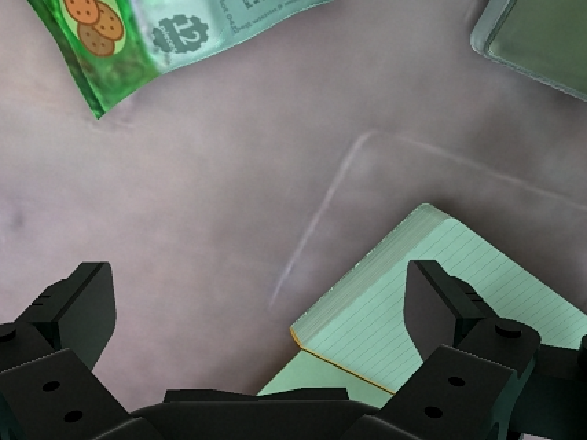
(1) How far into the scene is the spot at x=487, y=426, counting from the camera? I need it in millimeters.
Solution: 71 millimeters
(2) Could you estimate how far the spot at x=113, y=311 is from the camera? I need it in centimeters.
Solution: 14.1 centimeters
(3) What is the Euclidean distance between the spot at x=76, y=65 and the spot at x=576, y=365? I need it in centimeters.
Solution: 22.6 centimeters
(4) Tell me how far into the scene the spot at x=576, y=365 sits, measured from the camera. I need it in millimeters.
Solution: 99 millimeters
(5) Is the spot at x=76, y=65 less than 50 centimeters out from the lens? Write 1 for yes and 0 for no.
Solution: 1
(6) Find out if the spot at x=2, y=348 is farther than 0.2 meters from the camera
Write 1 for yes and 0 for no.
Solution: 0
